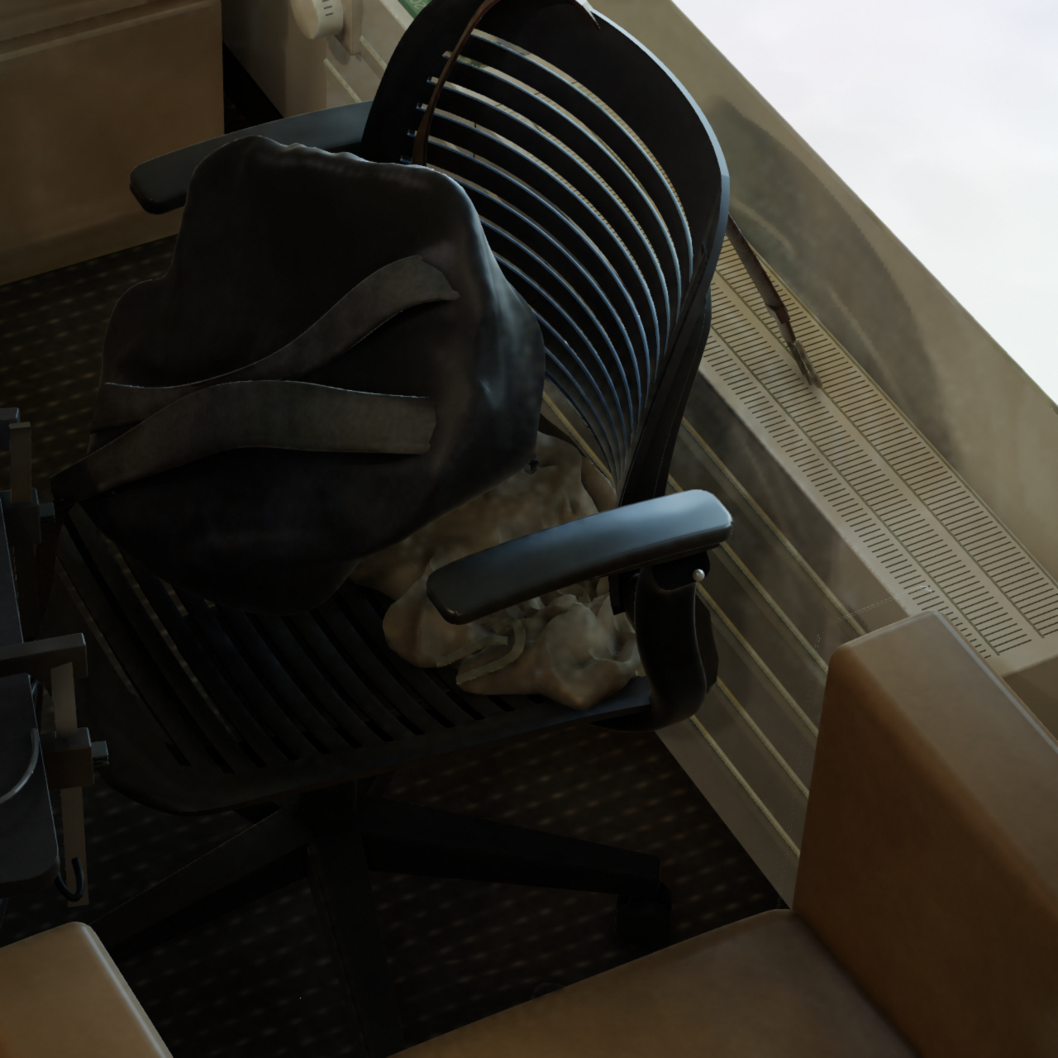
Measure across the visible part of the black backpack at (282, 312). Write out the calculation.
Actual size ≈ 36.7 cm
Endpoints: (274, 140), (297, 614)
Apparent size = √((297 − 274)² + (614 − 140)²) = 475 px
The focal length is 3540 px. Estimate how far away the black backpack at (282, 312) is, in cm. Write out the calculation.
Depth = focal length × actual size ÷ apparent size = 3540 × 36.7 ÷ 475 = 273.5 cm
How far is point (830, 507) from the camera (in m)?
2.763
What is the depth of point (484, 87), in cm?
282.2
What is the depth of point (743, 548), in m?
2.903
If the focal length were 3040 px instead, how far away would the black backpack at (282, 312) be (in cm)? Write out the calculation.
Depth = focal length × actual size ÷ apparent size = 3040 × 36.7 ÷ 475 = 234.9 cm
